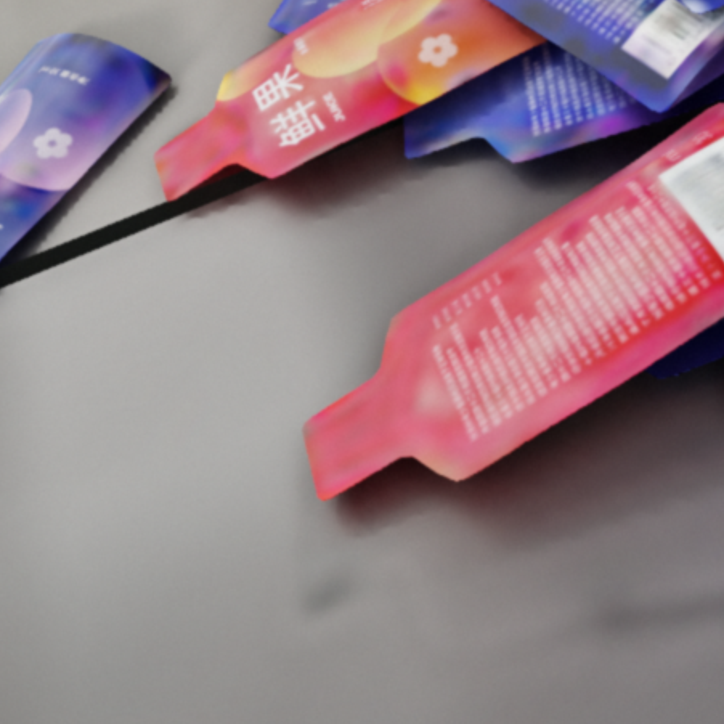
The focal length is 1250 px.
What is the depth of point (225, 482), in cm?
32.2
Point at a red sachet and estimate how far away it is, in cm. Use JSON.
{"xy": [386, 60], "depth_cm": 37.9}
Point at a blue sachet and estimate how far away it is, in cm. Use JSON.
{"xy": [29, 114], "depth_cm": 41.9}
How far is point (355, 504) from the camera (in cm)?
30.8
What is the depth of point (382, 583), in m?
0.29
